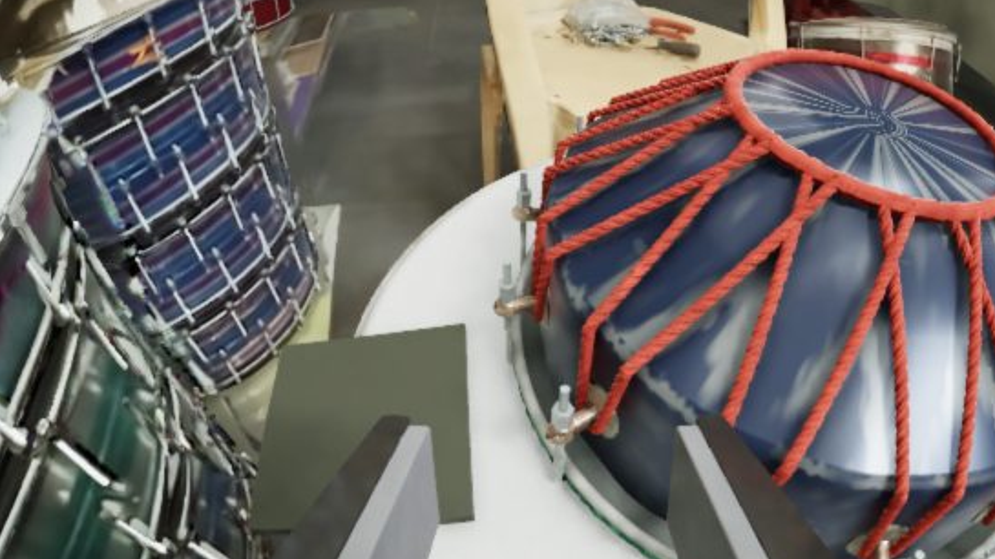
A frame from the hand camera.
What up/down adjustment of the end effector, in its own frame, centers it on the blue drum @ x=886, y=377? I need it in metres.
0.035 m down

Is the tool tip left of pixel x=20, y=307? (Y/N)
N

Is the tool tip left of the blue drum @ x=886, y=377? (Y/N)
Y

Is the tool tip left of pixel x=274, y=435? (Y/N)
N

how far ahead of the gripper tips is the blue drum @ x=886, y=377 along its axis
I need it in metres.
Around 0.113 m

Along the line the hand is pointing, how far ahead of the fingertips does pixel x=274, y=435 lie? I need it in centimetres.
Around 21.7 cm

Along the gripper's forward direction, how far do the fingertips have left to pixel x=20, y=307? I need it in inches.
Around 5.5 in

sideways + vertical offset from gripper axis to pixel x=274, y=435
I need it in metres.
0.177 m left, 0.118 m down

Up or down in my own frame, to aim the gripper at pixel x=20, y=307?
Down

